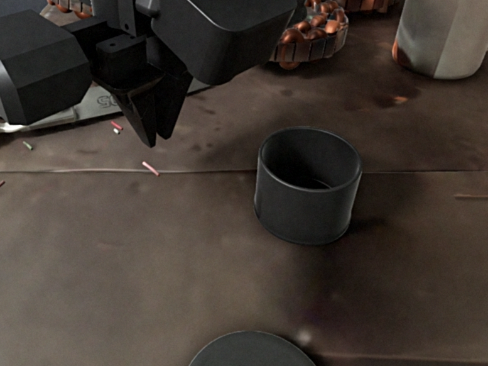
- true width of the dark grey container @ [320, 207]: 5 cm.
